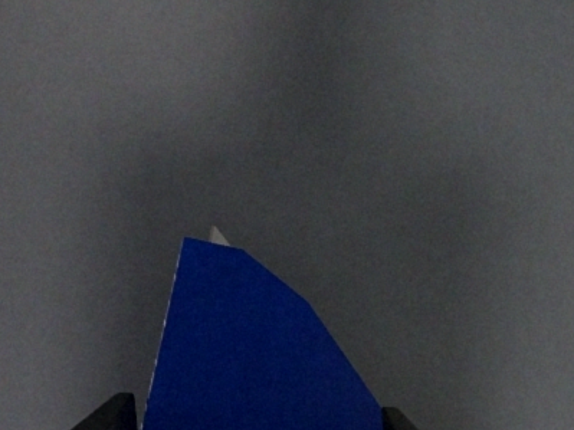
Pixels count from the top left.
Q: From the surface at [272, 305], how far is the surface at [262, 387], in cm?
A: 1.3 cm.
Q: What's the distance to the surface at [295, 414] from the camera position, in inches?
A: 3.6 in.
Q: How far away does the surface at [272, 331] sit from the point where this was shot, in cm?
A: 9.2 cm.
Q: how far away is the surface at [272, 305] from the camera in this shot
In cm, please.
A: 9.3 cm.
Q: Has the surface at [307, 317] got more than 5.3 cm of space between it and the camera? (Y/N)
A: Y.
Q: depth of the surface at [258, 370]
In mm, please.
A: 92 mm.
